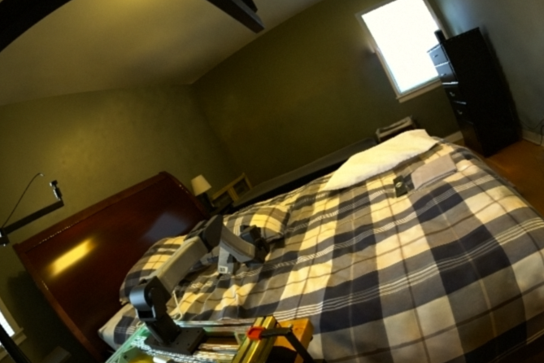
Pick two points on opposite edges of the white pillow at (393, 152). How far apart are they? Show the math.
Actual size ≈ 61.7 cm
Edge pixels: (326, 183), (430, 136)
Size in the image = sqrt((430 - 326)^2 + (183 - 136)^2) = 114 px
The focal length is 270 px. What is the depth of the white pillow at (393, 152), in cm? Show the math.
Depth = focal length * actual size / size in the image = 270 * 61.7 / 114 = 146.1 cm
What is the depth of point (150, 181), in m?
2.198
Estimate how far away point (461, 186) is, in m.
0.766
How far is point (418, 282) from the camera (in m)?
0.523
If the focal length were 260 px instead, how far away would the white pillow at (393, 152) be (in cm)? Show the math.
Depth = focal length * actual size / size in the image = 260 * 61.7 / 114 = 140.7 cm
